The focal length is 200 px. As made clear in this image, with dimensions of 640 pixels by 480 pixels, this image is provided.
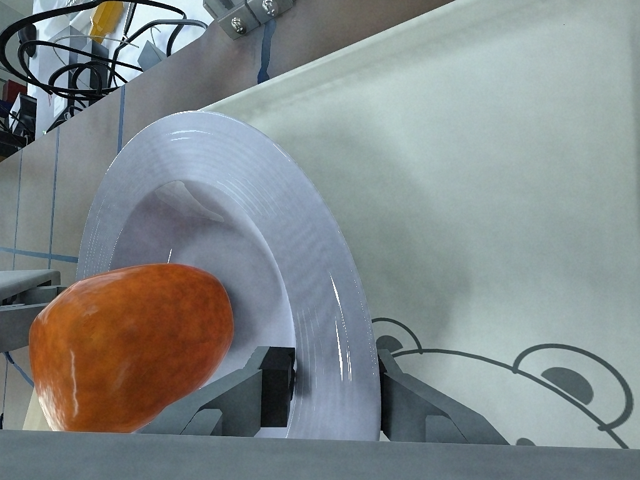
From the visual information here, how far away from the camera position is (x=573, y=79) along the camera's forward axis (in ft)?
0.281

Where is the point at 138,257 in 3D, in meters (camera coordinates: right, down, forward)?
(-0.132, 0.013, 0.144)

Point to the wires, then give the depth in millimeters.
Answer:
(70,9), 264 millimeters

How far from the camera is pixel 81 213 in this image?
0.308 m

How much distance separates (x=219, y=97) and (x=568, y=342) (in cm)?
28.3

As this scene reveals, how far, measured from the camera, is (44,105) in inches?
22.75

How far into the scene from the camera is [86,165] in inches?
12.08

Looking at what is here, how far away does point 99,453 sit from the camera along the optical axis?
2.8 cm

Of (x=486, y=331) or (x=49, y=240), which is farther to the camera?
(x=49, y=240)

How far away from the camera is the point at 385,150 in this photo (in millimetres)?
117

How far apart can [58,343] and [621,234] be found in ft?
0.678

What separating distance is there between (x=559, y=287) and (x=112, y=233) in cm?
25.0

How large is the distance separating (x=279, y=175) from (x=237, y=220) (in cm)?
5.5

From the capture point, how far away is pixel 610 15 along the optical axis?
0.268 feet

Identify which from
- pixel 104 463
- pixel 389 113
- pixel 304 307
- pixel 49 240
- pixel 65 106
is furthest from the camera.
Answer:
pixel 65 106

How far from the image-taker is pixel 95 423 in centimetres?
6.4

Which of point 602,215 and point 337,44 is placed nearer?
point 602,215

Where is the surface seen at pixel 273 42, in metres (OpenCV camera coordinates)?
(-0.037, -0.159, 0.160)
